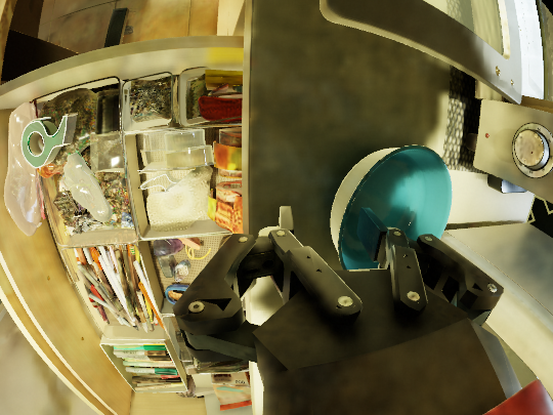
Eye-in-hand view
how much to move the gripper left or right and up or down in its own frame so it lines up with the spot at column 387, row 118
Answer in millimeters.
It's 55mm to the right and 73mm up in the gripper's frame.

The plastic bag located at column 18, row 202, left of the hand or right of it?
It's left for the plastic bag located at column 18, row 202.

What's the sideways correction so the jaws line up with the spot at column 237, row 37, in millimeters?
About 69mm to the left.

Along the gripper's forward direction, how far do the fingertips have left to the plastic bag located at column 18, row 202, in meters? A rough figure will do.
Looks like 0.04m.

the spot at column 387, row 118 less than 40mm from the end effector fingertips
no

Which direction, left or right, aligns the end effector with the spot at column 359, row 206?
Right!

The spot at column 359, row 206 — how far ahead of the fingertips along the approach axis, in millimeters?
22mm along the approach axis.

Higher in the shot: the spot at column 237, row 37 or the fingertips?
The spot at column 237, row 37 is higher in the shot.

